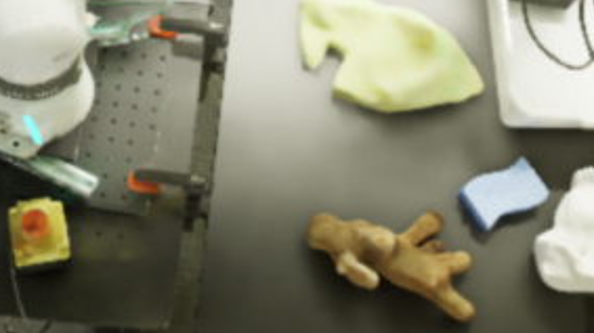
The distance from the camera to the yellow-green cloth seen at x=364, y=30 comes out to 1.36 m.
Along the camera's viewing axis, pixel x=406, y=156 is 1.33 m out.
The additional distance from the camera to the blue sponge seen at x=517, y=183, beyond the emergency stop switch seen at x=36, y=250, is 0.25 m.
